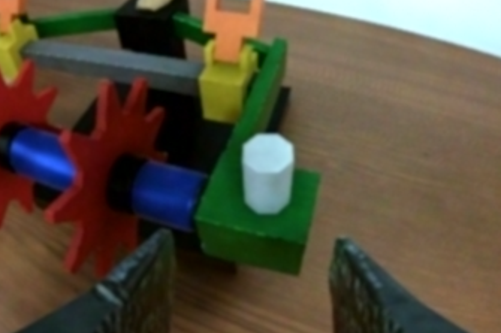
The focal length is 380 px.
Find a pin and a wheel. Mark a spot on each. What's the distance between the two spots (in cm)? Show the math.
Pin: at (271, 175), depth ≈ 10.3 cm
Wheel: at (3, 115), depth ≈ 14.4 cm
Difference in the image plane ≈ 12.3 cm
Depth difference = 14.4 − 10.3 = 4.1 cm
Distance = √(difference in the image plane² + depth difference²) = √(12.3² + 4.1²) = 13.0 cm
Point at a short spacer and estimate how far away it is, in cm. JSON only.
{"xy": [160, 203], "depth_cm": 12.7}
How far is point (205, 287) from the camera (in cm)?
23.2
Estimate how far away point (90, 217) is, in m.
0.121
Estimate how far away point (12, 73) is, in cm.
20.1
